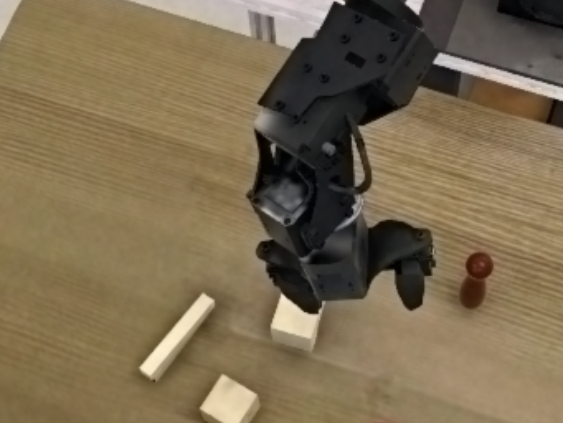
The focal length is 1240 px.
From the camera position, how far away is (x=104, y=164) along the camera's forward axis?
0.938 m

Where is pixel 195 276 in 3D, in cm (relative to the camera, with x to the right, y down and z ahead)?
(-6.2, 4.7, 89.6)

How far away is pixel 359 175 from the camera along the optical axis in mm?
924

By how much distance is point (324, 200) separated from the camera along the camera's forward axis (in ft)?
2.048

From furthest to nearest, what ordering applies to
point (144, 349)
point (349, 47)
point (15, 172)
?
point (15, 172)
point (144, 349)
point (349, 47)

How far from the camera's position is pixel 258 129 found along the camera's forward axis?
0.614 metres

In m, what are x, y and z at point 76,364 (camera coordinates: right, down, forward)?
(-0.144, 0.107, 0.873)

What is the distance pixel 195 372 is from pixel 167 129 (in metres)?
0.194

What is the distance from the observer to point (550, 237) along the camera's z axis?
0.896 metres

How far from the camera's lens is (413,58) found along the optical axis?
0.595m

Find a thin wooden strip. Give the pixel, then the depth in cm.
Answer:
(157, 359), 85.1 cm

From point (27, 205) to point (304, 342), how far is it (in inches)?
9.31

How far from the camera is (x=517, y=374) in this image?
2.805ft

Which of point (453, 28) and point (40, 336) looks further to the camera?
point (453, 28)

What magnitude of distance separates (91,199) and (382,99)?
36.5cm

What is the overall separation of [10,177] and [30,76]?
0.087 metres

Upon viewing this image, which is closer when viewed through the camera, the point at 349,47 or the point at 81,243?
the point at 349,47

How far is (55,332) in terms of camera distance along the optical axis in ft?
2.899
